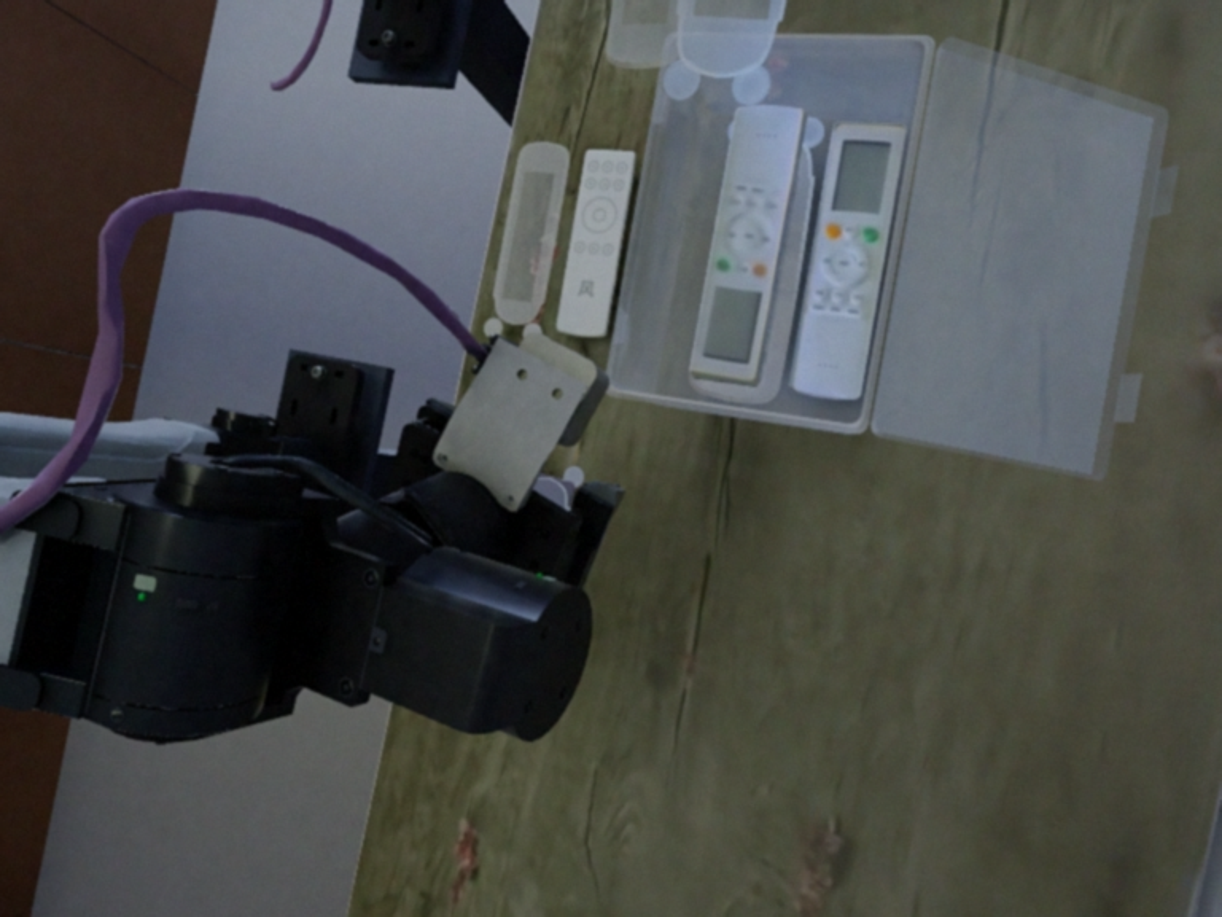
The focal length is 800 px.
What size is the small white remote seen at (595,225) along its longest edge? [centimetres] It measures roughly 14.9 centimetres.
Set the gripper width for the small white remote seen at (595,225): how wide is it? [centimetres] I'd put it at 4.3 centimetres.
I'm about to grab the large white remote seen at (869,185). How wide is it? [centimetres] Around 5.0 centimetres across.
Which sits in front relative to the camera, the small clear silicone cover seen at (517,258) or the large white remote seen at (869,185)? The large white remote is nearer.
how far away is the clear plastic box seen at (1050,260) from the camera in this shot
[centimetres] It's roughly 52.1 centimetres from the lens.
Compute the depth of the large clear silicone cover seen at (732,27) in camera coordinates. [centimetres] 47.9 centimetres, roughly.
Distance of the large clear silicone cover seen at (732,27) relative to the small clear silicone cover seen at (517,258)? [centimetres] Around 26.3 centimetres.
